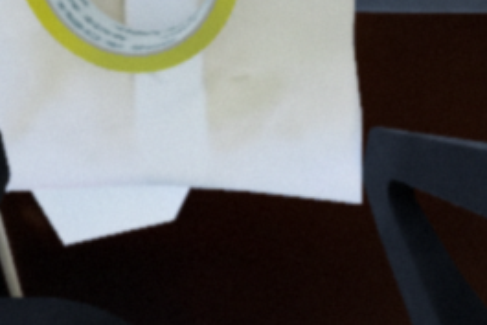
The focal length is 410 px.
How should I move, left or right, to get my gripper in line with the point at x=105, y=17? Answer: Left.
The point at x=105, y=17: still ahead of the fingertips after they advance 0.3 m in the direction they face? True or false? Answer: False.
